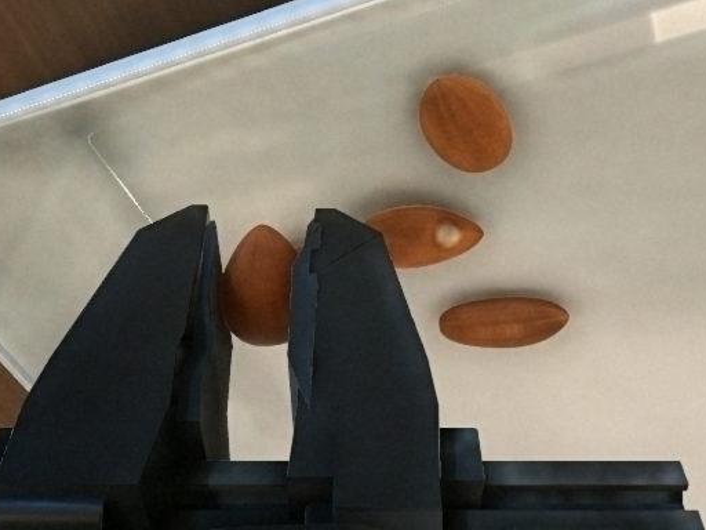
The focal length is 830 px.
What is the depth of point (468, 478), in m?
0.088
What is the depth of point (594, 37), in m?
0.122
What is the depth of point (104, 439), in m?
0.083
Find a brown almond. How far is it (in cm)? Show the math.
Pixel: (477, 135)
Edges: (435, 153), (494, 94)
Span in the image = sqrt((494 - 435)^2 + (153 - 94)^2) = 83 px
Actual span ≈ 1.3 cm
Depth = focal length * actual span / span in the image = 830 * 1.3 / 83 = 13.0 cm
